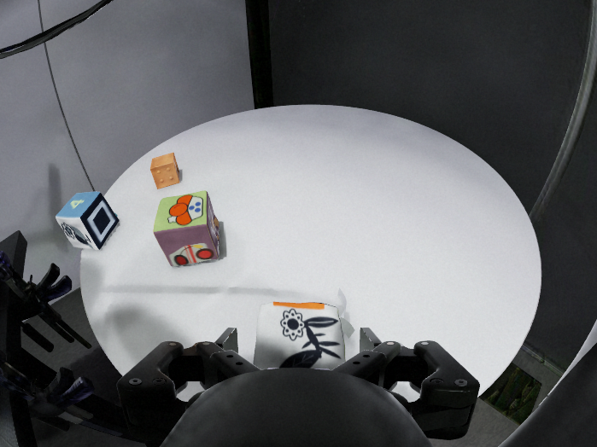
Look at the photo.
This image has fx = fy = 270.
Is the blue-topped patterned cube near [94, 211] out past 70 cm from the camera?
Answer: No
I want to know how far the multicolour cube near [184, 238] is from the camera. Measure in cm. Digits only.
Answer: 32.8
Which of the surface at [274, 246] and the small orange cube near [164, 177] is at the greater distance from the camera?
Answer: small orange cube near [164, 177]
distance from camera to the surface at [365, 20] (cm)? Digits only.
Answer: 78.7
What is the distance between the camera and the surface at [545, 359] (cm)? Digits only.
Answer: 75.9
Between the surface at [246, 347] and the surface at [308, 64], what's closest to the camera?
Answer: surface at [246, 347]
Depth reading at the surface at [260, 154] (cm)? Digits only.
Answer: 62.0
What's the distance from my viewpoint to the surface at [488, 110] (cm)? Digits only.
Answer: 63.7
